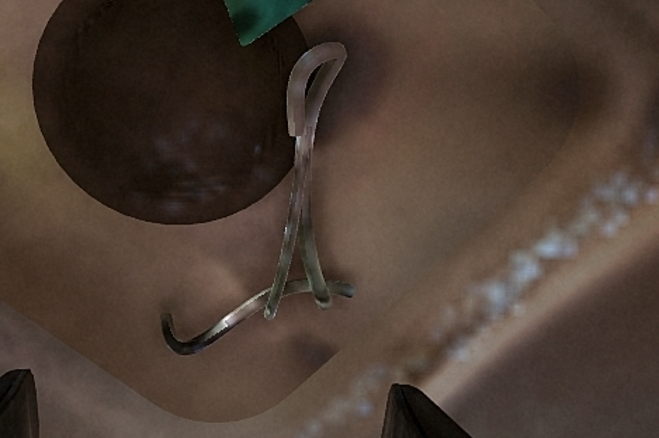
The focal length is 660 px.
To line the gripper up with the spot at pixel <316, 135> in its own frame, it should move 3.3 cm to the right and 1.5 cm down.
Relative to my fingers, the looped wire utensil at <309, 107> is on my right.
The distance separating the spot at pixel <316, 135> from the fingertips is 15.7 cm.
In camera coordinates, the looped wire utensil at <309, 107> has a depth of 22.7 cm.
